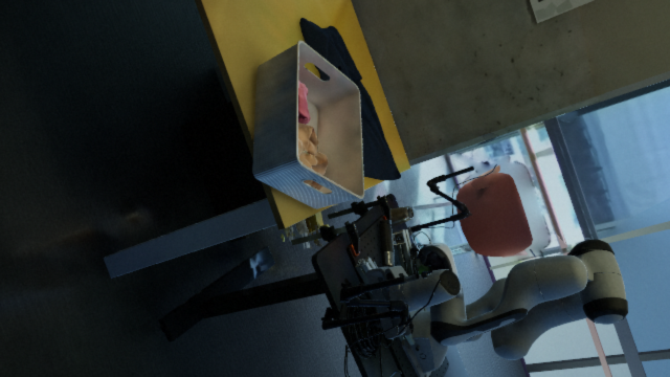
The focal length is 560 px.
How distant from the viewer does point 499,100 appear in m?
2.03

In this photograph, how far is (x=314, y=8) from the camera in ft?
6.42

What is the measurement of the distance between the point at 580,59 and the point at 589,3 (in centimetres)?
17.8

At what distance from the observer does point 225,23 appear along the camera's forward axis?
1.51m

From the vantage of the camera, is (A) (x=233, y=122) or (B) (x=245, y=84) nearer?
(B) (x=245, y=84)

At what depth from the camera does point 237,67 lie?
1.50 metres

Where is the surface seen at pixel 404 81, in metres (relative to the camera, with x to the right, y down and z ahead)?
(0.275, -0.424, 2.191)

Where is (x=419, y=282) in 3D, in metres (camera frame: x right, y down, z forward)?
(0.223, 0.248, 1.467)

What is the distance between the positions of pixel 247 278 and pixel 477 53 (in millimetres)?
1273

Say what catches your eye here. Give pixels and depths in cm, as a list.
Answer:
- white plastic basket (342, 118): 168.9 cm

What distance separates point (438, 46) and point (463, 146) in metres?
0.39

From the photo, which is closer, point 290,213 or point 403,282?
point 403,282

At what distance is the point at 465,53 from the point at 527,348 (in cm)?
106.7

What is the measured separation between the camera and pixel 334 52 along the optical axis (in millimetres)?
1871

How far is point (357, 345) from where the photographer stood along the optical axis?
160.2cm

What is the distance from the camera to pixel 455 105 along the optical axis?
6.937 ft

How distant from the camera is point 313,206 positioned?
158.7 centimetres
